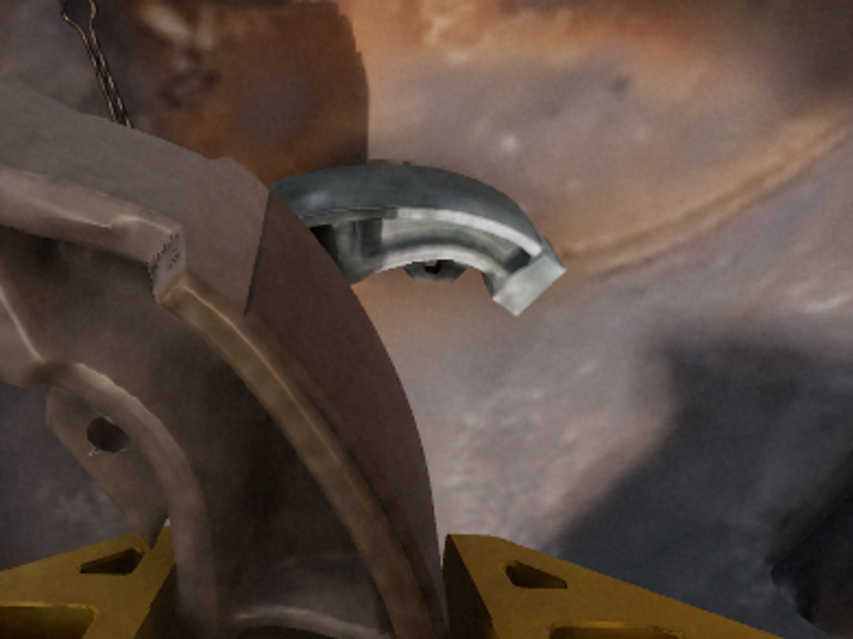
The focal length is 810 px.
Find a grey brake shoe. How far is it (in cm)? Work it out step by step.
Pixel: (524, 267)
Edge pixels: (408, 274), (427, 168)
Apparent span = sqrt((427 - 408)^2 + (274 - 168)^2) = 108 px
True span ≈ 2.5 cm
Depth = focal length * true span / apparent span = 810 * 2.5 / 108 = 18.8 cm
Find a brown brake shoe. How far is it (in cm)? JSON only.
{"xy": [275, 596], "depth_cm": 7.4}
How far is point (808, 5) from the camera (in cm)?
17.5
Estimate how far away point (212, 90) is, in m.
0.185
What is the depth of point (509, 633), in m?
0.065
